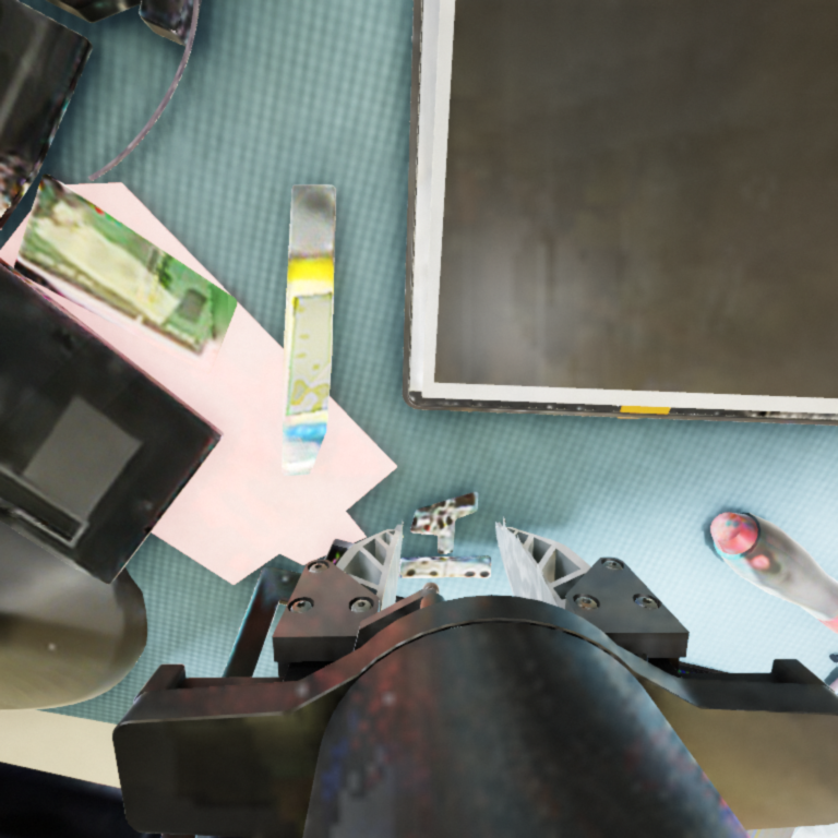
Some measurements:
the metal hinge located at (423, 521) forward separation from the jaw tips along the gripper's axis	0.6cm
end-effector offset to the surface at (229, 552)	10.1cm to the left, 2.4cm down, 0.8cm forward
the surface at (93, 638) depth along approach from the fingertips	1.3cm
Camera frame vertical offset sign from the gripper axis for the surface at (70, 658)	Down
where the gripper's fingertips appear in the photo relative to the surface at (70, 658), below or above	Above
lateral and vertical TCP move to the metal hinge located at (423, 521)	1.1cm to the left, 0.6cm down
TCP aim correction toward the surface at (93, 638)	17.6cm to the left, 7.4cm down
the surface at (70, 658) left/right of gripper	Left
